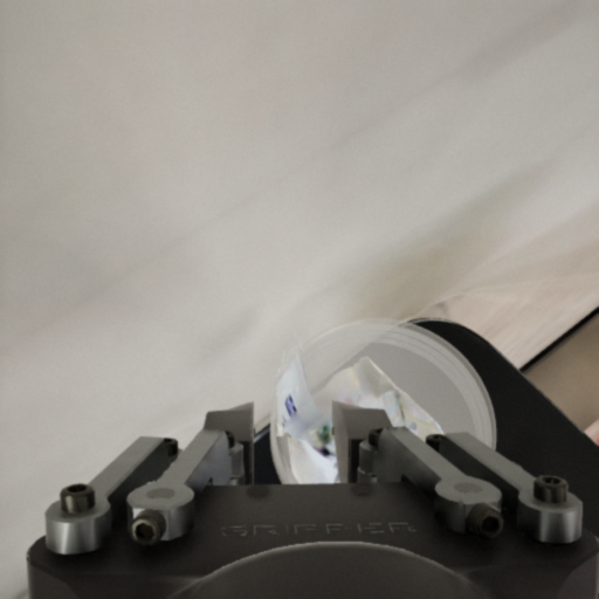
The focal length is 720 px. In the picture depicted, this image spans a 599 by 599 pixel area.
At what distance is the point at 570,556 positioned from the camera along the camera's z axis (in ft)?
0.366

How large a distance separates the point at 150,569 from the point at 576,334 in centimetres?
124.6

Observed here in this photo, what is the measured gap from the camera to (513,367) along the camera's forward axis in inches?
17.63

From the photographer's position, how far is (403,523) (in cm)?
12.3

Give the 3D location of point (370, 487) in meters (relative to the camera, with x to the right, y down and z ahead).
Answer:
(0.014, 0.036, 0.139)

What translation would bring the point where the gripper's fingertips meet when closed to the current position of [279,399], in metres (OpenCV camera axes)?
(-0.005, 0.003, 0.046)

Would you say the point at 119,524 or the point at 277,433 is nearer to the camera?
the point at 119,524

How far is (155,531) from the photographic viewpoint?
11.2cm

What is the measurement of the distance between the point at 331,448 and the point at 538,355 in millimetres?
961

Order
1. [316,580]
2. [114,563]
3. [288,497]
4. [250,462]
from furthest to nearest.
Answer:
1. [250,462]
2. [288,497]
3. [114,563]
4. [316,580]

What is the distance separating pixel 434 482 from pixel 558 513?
23 millimetres

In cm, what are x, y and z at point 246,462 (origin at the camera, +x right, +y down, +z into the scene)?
(-1.3, 3.9, 17.2)

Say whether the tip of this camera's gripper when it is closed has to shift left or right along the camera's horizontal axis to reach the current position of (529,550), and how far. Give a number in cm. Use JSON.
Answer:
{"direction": "right", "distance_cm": 3.9}

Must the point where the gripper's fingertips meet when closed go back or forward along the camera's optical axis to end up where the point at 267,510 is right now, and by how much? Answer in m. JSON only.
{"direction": "back", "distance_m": 0.105}

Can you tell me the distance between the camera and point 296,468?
11.79 inches

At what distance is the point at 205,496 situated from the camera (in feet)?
0.441

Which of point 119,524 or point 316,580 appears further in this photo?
point 119,524

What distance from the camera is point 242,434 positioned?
176 millimetres

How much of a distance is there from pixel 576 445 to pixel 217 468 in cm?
33.7

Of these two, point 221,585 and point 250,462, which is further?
point 250,462

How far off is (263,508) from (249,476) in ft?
0.146

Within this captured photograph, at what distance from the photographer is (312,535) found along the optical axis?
0.119m

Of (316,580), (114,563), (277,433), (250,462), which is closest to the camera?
(316,580)

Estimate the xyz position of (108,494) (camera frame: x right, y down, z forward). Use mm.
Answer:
(-32, 33, 120)

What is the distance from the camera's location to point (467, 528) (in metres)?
0.117

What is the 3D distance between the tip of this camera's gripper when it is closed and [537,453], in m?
0.244

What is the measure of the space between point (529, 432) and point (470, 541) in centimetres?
33.3
